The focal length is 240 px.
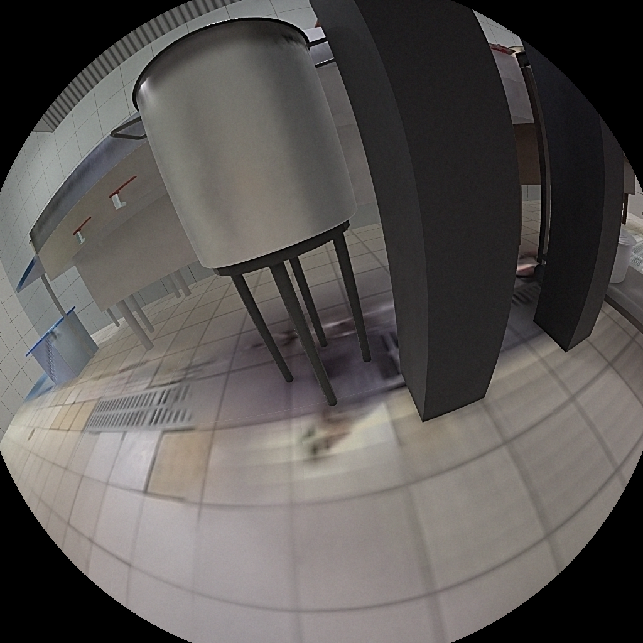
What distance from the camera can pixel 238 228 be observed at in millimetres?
248

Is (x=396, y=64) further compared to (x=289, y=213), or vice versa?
(x=289, y=213)

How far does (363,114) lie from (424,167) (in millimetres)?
127

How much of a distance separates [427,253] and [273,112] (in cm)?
22.5

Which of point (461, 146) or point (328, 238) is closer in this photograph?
point (461, 146)

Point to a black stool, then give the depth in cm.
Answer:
(277, 261), 29.3 cm

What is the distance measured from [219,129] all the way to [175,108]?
7.2 cm

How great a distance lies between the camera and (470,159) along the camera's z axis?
159 millimetres

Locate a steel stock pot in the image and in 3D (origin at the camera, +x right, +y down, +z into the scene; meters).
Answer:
(226, 87), at (-0.100, -0.249, 0.152)

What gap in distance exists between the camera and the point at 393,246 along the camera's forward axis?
309 mm

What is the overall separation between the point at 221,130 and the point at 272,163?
72mm

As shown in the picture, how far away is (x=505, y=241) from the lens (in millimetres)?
207

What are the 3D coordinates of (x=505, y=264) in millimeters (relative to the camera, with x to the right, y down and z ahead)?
(224, -69, 224)

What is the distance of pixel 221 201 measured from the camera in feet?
0.75

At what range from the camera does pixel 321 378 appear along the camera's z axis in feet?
1.43

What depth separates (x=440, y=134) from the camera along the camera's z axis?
148 mm

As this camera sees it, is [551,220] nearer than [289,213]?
No

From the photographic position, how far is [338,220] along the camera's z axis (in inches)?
11.29

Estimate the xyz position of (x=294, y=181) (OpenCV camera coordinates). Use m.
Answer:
(-0.030, -0.156, 0.234)
